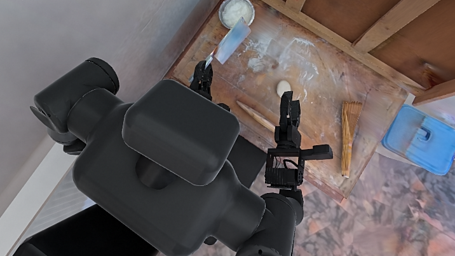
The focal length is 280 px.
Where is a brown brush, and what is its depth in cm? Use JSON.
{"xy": [352, 118], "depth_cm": 109.8}
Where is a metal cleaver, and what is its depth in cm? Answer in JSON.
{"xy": [224, 49], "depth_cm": 104.9}
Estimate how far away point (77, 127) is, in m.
0.49
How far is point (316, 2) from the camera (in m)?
1.02
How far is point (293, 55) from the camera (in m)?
1.19
